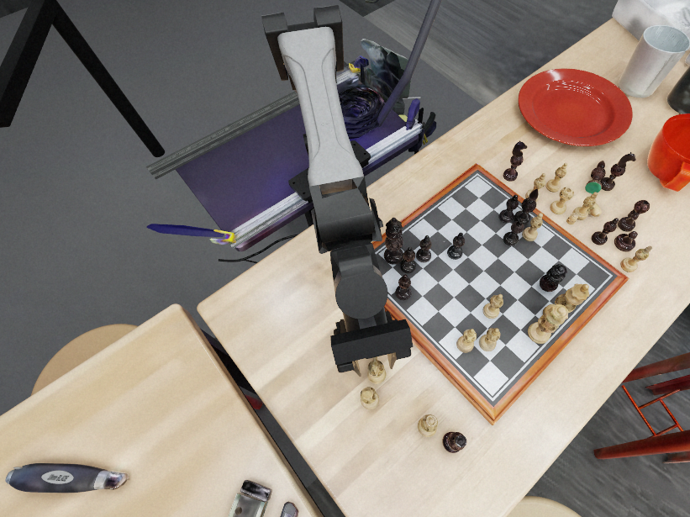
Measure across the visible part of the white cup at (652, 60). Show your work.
Actual size ≈ 9.4 cm
Edge pixels: (635, 47), (668, 73)
Size in the image = sqrt((668 - 635)^2 + (73 - 47)^2) = 42 px
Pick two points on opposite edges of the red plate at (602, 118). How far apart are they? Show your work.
Actual size ≈ 25.5 cm
Edge pixels: (518, 96), (631, 118)
Size in the image = sqrt((631 - 518)^2 + (118 - 96)^2) = 115 px
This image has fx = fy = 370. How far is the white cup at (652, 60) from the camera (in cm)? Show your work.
Distance from the camera = focal length * actual size / size in the image = 370 * 9.4 / 42 = 82.8 cm
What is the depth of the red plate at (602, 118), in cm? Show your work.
Distance from the camera = focal length * actual size / size in the image = 370 * 25.5 / 115 = 82.0 cm
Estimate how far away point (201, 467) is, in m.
0.57
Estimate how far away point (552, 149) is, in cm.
84.0
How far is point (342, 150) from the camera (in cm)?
43.8
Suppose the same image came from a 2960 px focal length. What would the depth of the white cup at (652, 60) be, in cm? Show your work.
Distance from the camera = focal length * actual size / size in the image = 2960 * 9.4 / 42 = 662.5 cm
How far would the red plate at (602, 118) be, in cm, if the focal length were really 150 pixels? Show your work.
Distance from the camera = focal length * actual size / size in the image = 150 * 25.5 / 115 = 33.3 cm
